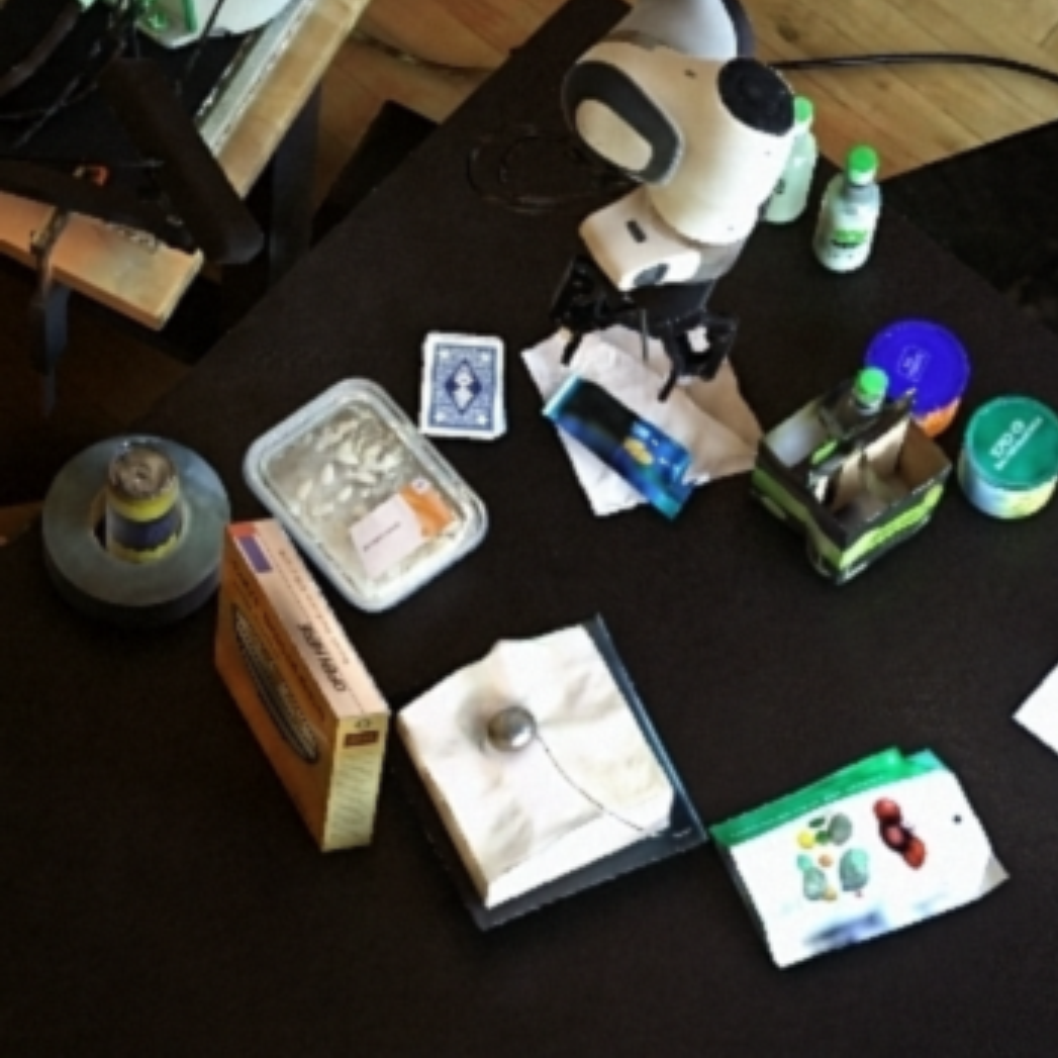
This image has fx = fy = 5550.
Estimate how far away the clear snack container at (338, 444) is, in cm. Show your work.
Physical span: about 18.5 cm
Edge pixels: (294, 412), (435, 575)
Apparent span = sqrt((435 - 294)^2 + (575 - 412)^2) = 216 px
Depth = focal length * physical span / apparent span = 5550 * 18.5 / 216 = 475.3 cm
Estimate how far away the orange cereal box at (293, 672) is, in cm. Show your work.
Physical span: about 25.1 cm
Edge pixels: (222, 549), (374, 812)
Apparent span = sqrt((374 - 222)^2 + (812 - 549)^2) = 304 px
Depth = focal length * physical span / apparent span = 5550 * 25.1 / 304 = 458.2 cm
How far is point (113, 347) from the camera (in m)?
5.496
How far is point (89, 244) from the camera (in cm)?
467.4
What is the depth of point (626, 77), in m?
4.258
